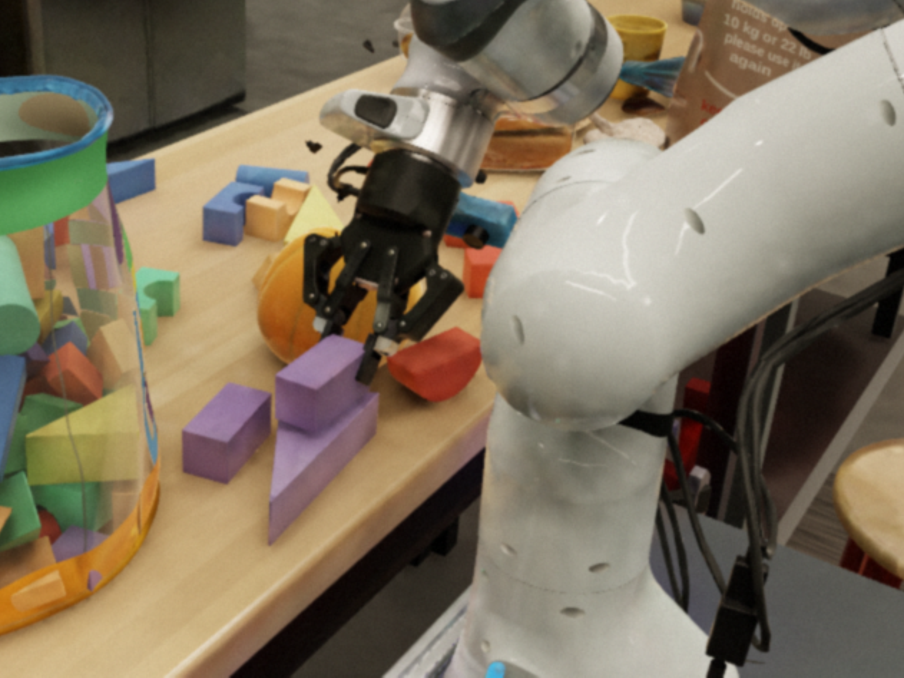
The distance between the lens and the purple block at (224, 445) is 0.940 meters.
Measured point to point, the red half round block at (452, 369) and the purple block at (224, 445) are 0.218 meters apart.
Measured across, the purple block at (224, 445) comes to 0.052 meters.
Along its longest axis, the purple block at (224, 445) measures 0.085 meters.
